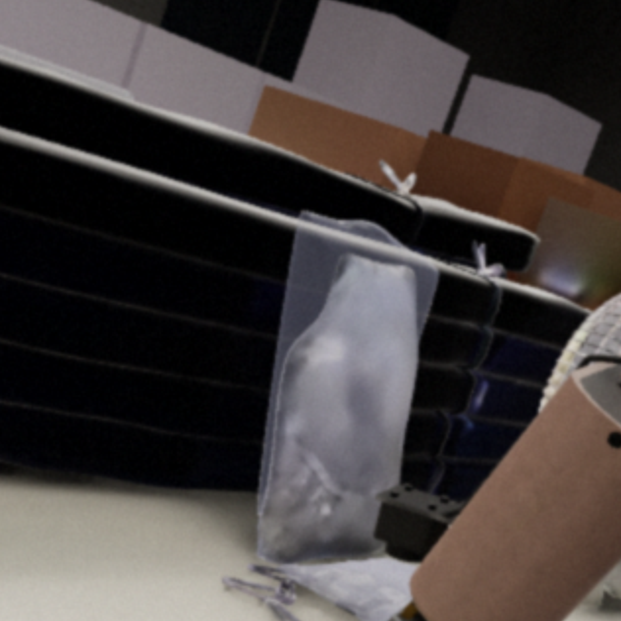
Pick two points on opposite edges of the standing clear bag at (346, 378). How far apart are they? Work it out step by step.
True size ≈ 25.0 cm
Edges: (316, 560), (372, 222)
Size in the image = sqrt((372 - 316)^2 + (560 - 222)^2) = 343 px
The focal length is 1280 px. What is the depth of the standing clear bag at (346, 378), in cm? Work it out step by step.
Depth = focal length * true size / size in the image = 1280 * 25.0 / 343 = 93.3 cm
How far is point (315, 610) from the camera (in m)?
0.81
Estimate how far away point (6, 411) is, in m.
0.83
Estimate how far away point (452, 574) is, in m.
0.43
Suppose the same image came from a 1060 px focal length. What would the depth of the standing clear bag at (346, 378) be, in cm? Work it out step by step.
Depth = focal length * true size / size in the image = 1060 * 25.0 / 343 = 77.3 cm
